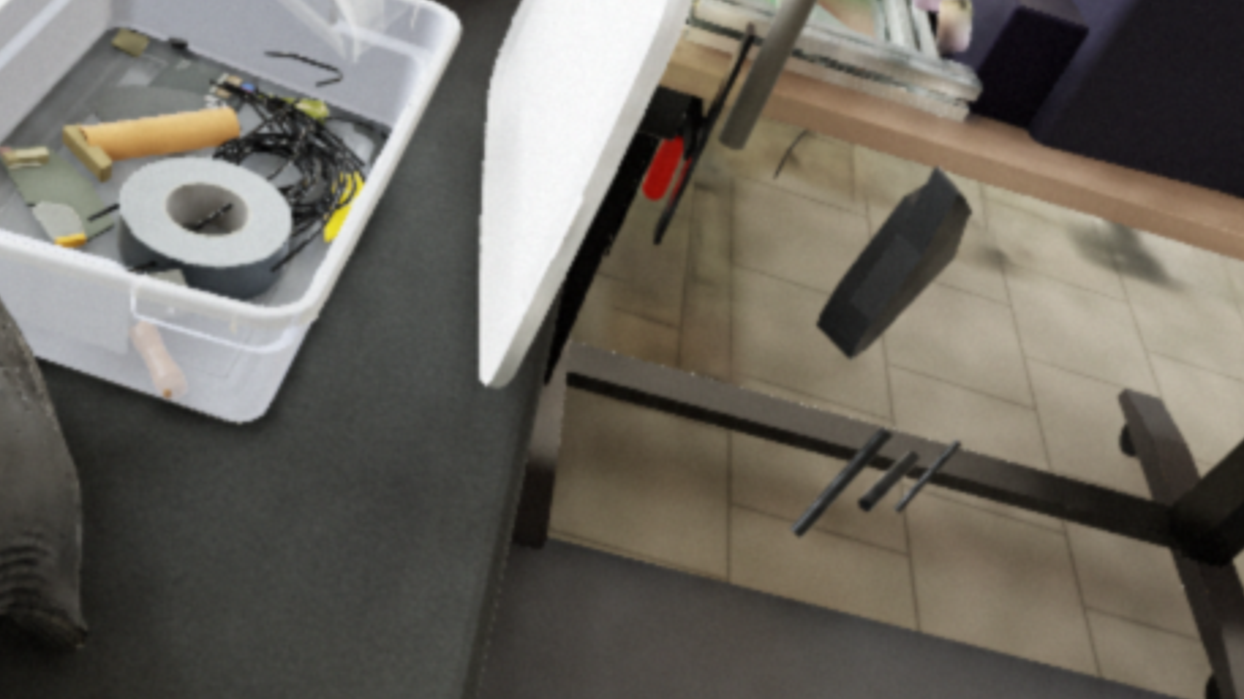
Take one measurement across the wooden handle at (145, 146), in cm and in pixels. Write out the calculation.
Physical size ≈ 16.9 cm
Opposite edges: (74, 155), (239, 135)
Size in the image = √((239 - 74)² + (155 - 135)²) = 166 px
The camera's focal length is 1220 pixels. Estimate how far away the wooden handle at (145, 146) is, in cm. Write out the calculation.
Depth = focal length × physical size / size in the image = 1220 × 16.9 / 166 = 124.2 cm
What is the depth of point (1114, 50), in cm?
108.5
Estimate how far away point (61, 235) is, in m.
1.119
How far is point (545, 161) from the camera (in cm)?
109.7
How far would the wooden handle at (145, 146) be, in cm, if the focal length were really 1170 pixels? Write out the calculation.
Depth = focal length × physical size / size in the image = 1170 × 16.9 / 166 = 119.1 cm
